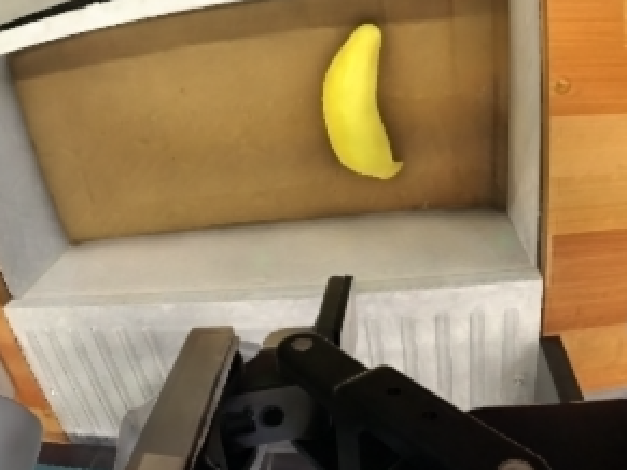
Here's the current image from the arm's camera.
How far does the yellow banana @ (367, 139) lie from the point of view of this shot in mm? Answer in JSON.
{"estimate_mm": 309}
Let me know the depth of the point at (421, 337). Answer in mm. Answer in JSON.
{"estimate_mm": 284}
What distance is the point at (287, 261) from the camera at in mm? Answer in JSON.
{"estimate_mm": 325}
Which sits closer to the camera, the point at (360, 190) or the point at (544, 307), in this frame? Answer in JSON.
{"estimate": "point at (544, 307)"}
